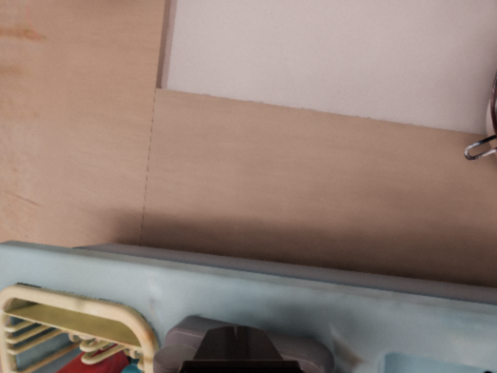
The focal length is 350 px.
Depth aside, aligning with pixel (160, 136) needs a move of 64 mm to the left and 97 mm up.
Relative to the gripper, the beige drying rack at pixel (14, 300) is on the left.
To be in line with pixel (226, 11), the fingertips should slide 6 mm to the left.
The arm brings its fingertips to pixel (348, 250) by translating the gripper 83 mm to the right, 13 mm up and 115 mm forward.
To point straight at pixel (226, 11), the robot's hand shifts in its camera picture up.
